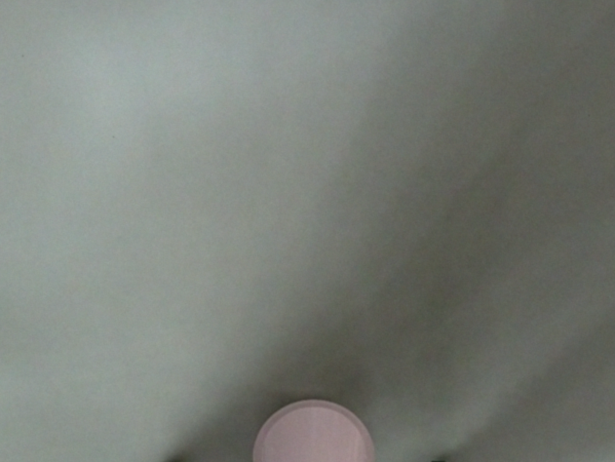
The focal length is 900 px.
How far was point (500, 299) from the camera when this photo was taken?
0.082 meters

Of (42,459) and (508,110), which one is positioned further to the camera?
(42,459)

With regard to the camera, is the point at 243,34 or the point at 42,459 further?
the point at 42,459

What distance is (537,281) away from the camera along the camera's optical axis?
0.080 m

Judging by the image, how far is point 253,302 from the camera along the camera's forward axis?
0.083 metres

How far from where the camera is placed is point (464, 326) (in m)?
0.086

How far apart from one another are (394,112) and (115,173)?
0.071ft

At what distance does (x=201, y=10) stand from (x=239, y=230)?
2.3 cm

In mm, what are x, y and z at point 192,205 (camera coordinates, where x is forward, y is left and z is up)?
(72, 9, 2)

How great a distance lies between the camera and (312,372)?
3.67 inches

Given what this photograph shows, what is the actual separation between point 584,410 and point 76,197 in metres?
0.061

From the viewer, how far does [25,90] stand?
0.062 m

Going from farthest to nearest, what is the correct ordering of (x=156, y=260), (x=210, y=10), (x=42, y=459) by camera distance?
(x=42, y=459) > (x=156, y=260) > (x=210, y=10)

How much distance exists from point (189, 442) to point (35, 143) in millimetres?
51

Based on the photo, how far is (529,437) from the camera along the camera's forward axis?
10.5 centimetres

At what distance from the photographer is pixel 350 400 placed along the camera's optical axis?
9.8cm

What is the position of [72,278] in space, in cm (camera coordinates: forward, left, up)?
(8.0, 2.1, -0.4)
